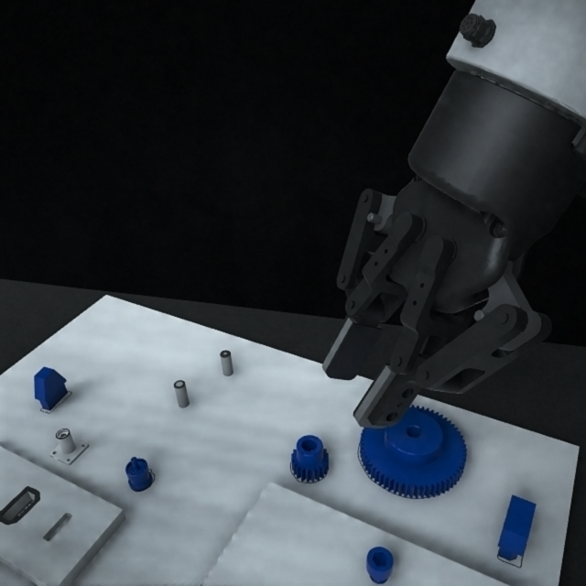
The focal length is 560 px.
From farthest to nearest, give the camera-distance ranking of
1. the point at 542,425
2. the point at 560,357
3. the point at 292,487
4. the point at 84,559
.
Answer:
1. the point at 560,357
2. the point at 542,425
3. the point at 292,487
4. the point at 84,559

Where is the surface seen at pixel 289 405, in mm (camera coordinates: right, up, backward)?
(-2, -76, -380)

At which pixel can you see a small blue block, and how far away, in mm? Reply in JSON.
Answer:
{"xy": [47, 377], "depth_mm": 375}

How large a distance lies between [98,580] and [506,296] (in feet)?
0.803

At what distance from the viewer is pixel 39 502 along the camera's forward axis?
0.317 m

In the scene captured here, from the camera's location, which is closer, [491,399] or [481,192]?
[481,192]

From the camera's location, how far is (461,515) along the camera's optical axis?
1.011 ft

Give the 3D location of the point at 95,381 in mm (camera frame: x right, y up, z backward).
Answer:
(-143, -64, -407)

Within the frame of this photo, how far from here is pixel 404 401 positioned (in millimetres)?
284

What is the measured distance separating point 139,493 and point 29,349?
0.610 ft

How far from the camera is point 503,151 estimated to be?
0.226 meters

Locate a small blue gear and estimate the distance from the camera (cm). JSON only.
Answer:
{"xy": [307, 460], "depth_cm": 32.2}

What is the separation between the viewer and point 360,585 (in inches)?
10.47

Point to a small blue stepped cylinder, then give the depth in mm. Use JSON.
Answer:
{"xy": [134, 473], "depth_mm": 324}

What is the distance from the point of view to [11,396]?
1.309 ft

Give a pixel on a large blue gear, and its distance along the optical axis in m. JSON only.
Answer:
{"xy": [432, 468], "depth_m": 0.322}

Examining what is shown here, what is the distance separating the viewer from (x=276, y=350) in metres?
0.426

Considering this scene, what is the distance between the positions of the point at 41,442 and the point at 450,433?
10.19 inches

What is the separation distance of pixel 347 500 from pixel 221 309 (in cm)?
21.3

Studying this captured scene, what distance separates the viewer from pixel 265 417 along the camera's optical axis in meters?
0.371

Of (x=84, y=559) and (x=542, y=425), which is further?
(x=542, y=425)
